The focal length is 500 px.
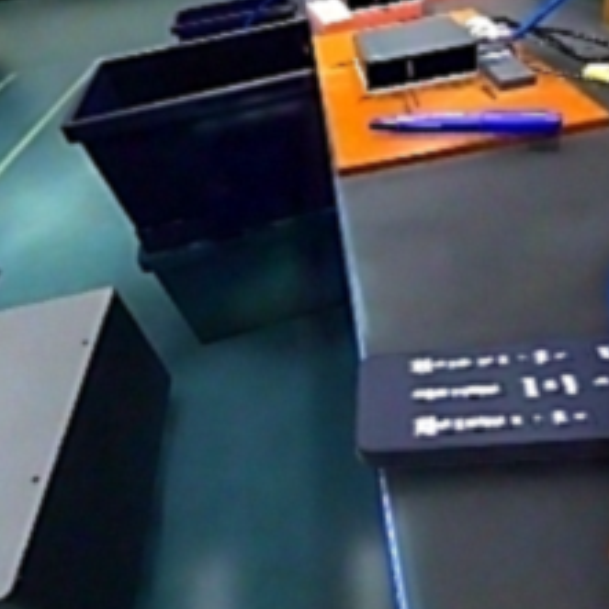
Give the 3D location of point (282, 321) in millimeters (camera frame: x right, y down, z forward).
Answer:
(-35, 40, 1305)

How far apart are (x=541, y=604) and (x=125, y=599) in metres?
0.822

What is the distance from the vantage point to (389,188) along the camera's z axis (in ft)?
1.129

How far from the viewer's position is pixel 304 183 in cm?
106.4

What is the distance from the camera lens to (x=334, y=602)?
79.7 cm

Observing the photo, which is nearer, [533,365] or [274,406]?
[533,365]

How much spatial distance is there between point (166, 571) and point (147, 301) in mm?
783

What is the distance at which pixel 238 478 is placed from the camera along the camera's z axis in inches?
39.73

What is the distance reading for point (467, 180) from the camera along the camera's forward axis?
0.330 meters

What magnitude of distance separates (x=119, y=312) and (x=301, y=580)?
57.6cm

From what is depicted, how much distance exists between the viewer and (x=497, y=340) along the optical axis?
22.3 cm

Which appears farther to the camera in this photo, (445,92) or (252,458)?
(252,458)

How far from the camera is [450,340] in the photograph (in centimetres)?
23.0

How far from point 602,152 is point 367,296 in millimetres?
208

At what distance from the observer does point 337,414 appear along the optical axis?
1055 millimetres

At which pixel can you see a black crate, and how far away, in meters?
(183, 144), 0.977 meters

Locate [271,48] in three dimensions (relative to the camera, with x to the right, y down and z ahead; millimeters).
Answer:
(-61, -626, 1234)

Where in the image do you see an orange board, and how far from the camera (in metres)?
(533, 89), 0.399 metres

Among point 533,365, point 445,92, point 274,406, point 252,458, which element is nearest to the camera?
point 533,365

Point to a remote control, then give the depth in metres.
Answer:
(524, 403), 0.177 metres
